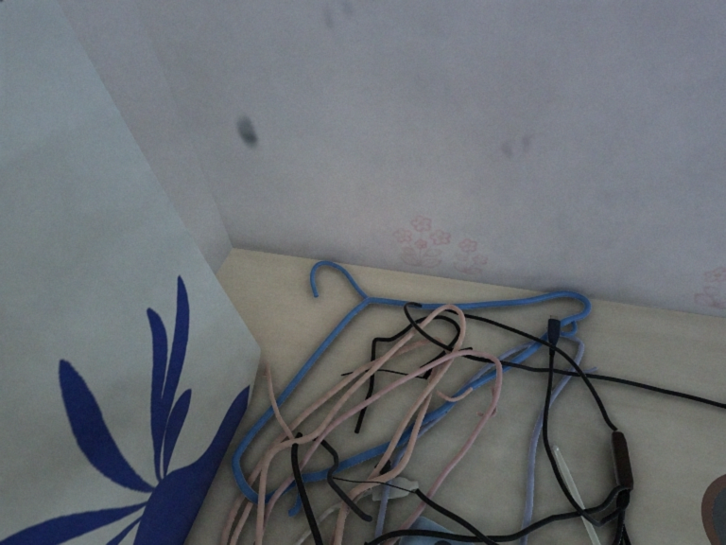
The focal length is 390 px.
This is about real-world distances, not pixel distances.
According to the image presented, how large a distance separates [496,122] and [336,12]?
15.7cm

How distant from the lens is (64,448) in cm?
19.3

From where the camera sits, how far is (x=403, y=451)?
1.128 ft

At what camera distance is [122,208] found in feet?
0.661

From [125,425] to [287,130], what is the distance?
0.942 ft

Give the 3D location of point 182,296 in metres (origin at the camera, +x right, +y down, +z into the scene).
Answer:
(-0.121, 0.016, 0.260)

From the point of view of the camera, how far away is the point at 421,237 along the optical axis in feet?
1.480

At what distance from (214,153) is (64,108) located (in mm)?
274

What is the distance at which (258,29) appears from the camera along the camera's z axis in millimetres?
323

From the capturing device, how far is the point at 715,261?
38.6 centimetres

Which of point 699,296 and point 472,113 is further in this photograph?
point 699,296

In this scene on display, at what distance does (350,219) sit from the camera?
455 mm

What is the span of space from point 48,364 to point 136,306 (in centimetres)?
5.2

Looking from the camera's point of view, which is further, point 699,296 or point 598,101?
point 699,296

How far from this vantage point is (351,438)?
0.363m

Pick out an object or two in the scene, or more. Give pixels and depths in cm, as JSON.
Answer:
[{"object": "black cable", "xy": [309, 511], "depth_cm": 29.0}, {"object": "long thin lavender strand", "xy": [529, 505], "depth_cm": 29.9}, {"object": "thin pink tube", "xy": [369, 373], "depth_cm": 36.9}, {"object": "blue hanger", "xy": [313, 360], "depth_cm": 40.8}]

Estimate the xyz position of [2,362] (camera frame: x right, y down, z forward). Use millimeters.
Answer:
(-147, 37, 158)
